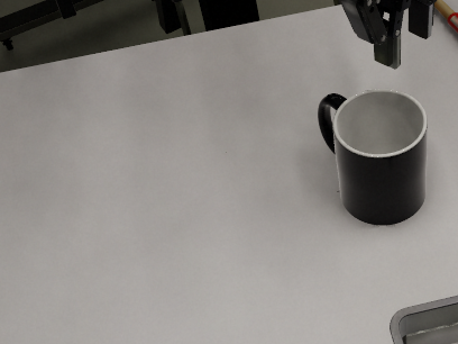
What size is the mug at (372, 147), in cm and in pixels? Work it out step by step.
Actual size: about 12.4 cm
Edges: (372, 89), (372, 224)
Size in pixels = 224 - 89 = 135 px
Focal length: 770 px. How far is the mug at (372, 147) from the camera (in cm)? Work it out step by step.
Distance from the camera = focal length * actual size / size in pixels = 770 * 12.4 / 135 = 70.7 cm
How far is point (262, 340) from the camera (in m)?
0.646
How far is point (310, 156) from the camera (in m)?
0.776
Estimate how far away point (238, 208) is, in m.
0.740
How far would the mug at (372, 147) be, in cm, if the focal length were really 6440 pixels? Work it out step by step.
Distance from the camera = focal length * actual size / size in pixels = 6440 * 12.4 / 135 = 591.5 cm
